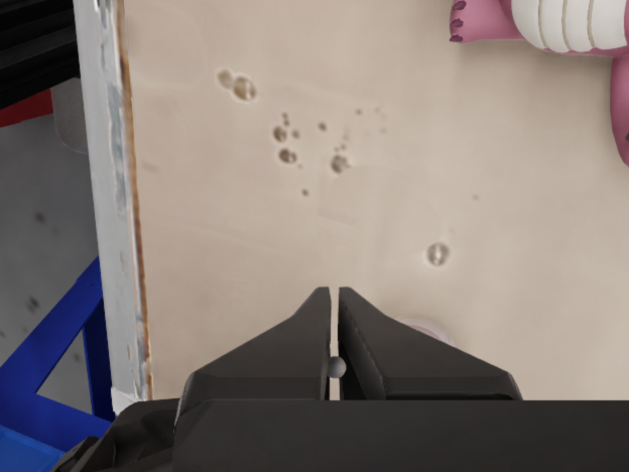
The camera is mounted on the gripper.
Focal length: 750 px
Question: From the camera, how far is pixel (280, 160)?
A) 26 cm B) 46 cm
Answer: A

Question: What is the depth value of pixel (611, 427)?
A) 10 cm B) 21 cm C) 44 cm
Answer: A

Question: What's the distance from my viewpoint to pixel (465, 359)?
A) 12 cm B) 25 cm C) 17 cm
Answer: A

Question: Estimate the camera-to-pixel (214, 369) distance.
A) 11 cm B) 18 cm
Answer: A

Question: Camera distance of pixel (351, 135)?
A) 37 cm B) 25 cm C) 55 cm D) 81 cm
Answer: B

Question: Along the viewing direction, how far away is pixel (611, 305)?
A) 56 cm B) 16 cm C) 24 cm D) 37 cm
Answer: C

